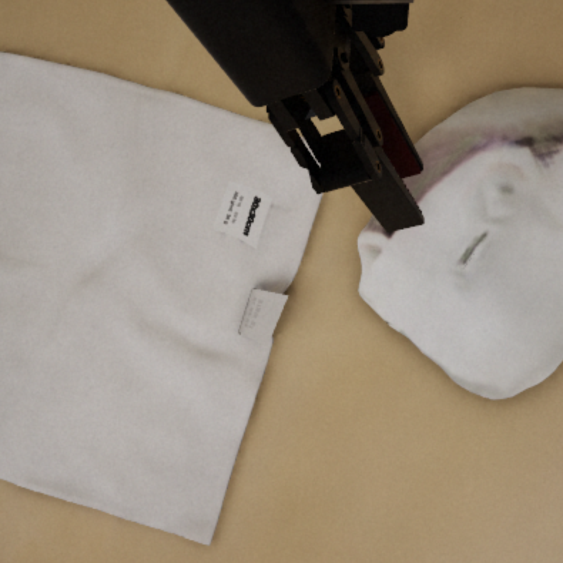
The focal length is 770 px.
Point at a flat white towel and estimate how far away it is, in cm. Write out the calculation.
Position in the image: (144, 245)
Edge pixels: (15, 484), (142, 85)
Apparent size = √((142 − 15)² + (484 − 85)²) = 419 px
Real size ≈ 30.6 cm
Distance from the camera = focal length × real size / apparent size = 770 × 30.6 / 419 = 56.2 cm
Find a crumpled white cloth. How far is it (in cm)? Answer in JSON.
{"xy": [503, 238], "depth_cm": 50.6}
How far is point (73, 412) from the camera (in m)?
0.56
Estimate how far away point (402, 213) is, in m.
0.43
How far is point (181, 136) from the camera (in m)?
0.56
